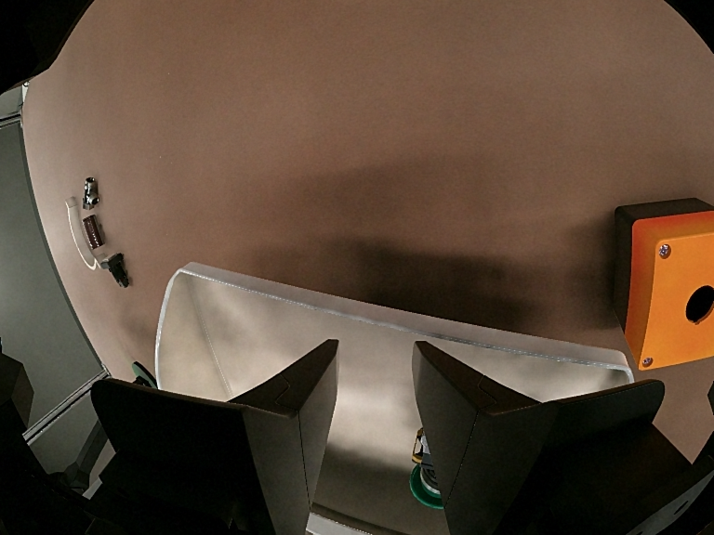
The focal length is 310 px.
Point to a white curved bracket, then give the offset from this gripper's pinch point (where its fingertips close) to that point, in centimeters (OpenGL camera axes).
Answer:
[75, 227], offset (-63.8, 12.1, -39.2)

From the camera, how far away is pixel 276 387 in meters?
0.06

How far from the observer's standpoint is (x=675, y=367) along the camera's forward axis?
0.15 m

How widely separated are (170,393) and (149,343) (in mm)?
667

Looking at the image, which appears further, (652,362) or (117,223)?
(117,223)

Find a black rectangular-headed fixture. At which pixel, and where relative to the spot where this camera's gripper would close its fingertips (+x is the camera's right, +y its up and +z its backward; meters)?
(113, 263), offset (-0.420, 0.038, -0.314)

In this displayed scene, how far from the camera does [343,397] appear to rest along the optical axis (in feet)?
0.59

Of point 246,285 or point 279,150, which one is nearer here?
point 246,285

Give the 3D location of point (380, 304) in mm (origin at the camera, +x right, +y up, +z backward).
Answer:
(19, -30, -252)

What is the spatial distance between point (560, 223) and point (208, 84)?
305 millimetres

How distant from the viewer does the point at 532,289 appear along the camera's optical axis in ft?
0.64

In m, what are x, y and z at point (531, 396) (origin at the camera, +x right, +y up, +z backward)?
(0.086, -0.064, -0.129)

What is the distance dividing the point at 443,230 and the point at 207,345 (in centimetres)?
18.9

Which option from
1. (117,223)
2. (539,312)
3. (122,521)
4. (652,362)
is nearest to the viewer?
(122,521)

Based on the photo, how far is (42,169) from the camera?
0.58 metres

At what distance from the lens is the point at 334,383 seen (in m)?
0.09

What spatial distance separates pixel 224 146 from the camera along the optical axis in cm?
25.1

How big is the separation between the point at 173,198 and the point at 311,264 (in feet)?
0.64

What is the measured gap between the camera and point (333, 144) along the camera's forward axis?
0.21 metres
